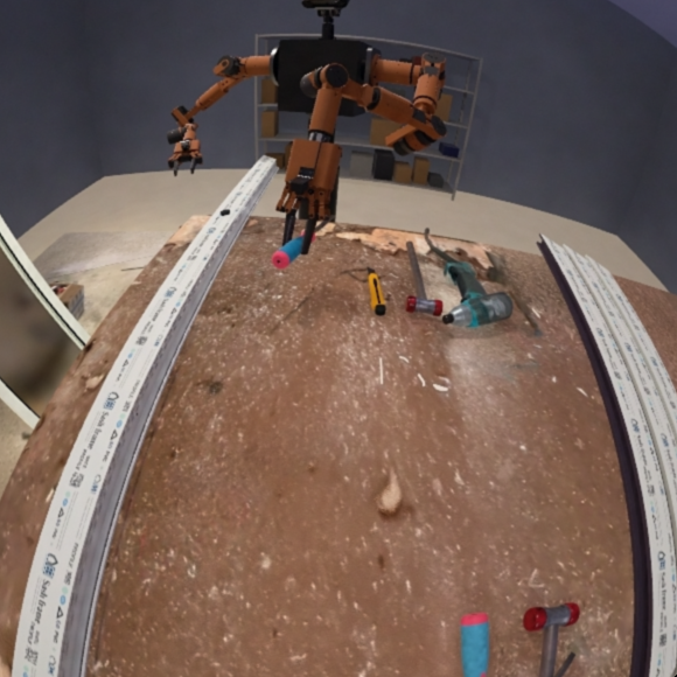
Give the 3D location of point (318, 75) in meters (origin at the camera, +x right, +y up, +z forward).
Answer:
(-0.034, 0.468, 0.473)

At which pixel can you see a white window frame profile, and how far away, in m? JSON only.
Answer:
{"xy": [62, 544], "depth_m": 0.251}

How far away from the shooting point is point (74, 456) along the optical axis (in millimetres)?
334

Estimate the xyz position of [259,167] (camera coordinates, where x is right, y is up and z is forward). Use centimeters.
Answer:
(-29.8, 64.9, 114.6)

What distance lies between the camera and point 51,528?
26.0 cm

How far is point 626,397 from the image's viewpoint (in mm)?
479

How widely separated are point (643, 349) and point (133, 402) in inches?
41.07

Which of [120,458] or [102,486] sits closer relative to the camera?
[102,486]

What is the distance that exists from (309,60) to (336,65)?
57.1 centimetres

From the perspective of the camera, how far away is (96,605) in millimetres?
236

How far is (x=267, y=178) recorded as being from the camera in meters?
1.14

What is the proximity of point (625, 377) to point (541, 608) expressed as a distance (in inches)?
19.33

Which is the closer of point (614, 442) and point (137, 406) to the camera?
point (137, 406)

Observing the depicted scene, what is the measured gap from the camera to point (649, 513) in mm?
315

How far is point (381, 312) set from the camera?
0.63 m

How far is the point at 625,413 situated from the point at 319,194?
0.68 m

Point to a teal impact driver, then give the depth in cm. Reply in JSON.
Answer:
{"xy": [484, 304], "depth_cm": 60.6}

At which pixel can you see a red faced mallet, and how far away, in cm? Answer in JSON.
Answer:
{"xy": [548, 615], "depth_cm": 24.7}

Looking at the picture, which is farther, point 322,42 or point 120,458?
point 322,42

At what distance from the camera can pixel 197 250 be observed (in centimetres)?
69.4
